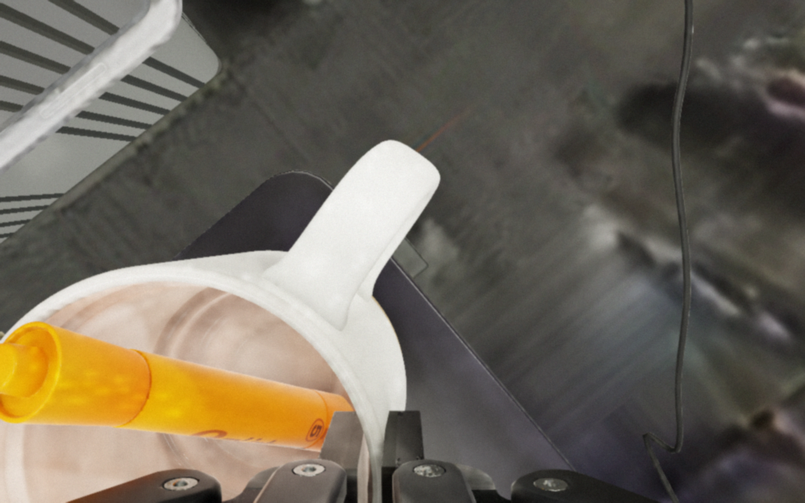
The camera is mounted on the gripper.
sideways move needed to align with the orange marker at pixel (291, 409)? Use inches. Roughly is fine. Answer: 1 inch left
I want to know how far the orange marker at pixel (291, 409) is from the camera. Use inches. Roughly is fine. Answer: approx. 7 inches
